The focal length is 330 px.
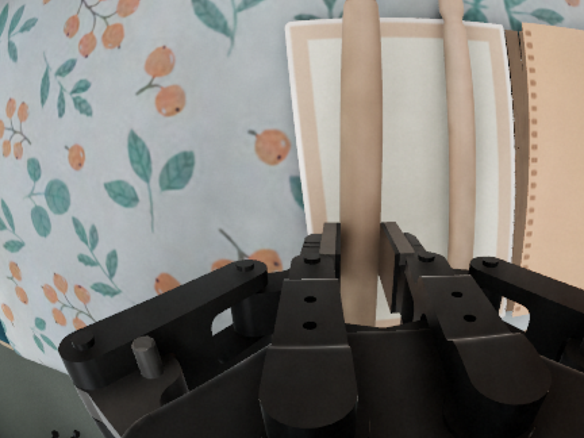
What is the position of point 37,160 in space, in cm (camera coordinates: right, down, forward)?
(-23.1, -4.5, 23.4)

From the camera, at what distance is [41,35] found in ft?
0.67

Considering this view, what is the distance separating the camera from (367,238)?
125mm

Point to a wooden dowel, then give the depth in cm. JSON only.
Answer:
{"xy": [360, 284], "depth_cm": 13.0}

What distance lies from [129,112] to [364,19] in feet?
0.59

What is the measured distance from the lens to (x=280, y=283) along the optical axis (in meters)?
0.09

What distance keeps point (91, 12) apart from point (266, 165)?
0.637 feet

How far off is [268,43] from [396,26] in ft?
0.26

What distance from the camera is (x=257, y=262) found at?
9.4 centimetres

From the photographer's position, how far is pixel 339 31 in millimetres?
170

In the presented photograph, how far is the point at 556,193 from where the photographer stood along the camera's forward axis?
17.2 centimetres

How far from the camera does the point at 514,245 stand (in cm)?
18.8

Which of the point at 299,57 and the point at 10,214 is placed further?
the point at 10,214

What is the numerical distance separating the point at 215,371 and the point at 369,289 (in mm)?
76

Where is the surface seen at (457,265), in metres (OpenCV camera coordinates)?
(0.099, 0.030, 0.183)

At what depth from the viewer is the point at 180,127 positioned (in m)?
0.21

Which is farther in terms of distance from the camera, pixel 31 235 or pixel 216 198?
pixel 31 235

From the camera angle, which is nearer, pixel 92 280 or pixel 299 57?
pixel 299 57
